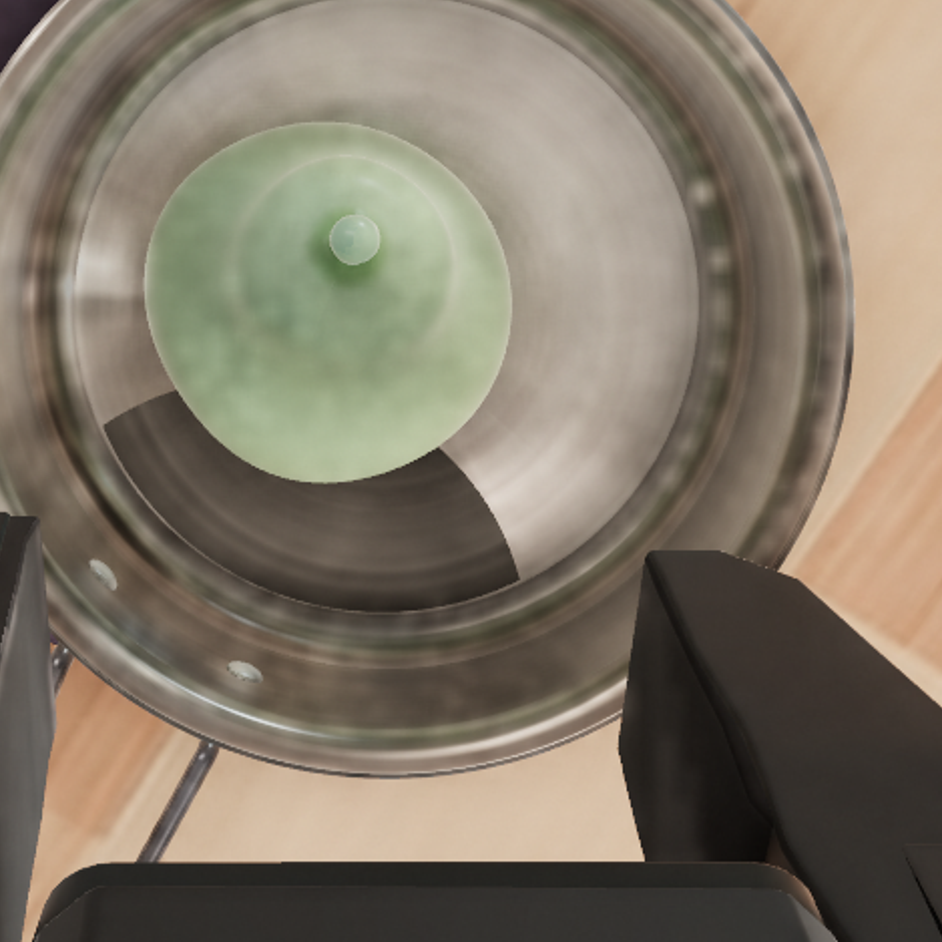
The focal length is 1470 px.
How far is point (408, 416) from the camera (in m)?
0.157
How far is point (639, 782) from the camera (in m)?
0.119
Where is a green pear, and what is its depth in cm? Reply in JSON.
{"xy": [262, 320], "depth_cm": 14.0}
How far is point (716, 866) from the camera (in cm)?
5.3
